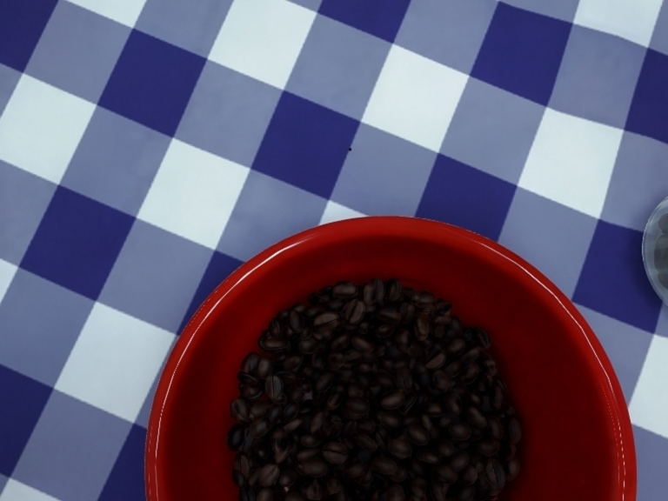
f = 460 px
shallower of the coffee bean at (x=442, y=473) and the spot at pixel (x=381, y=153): The coffee bean at (x=442, y=473).
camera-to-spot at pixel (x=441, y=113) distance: 224mm.
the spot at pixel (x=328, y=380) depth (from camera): 190mm.
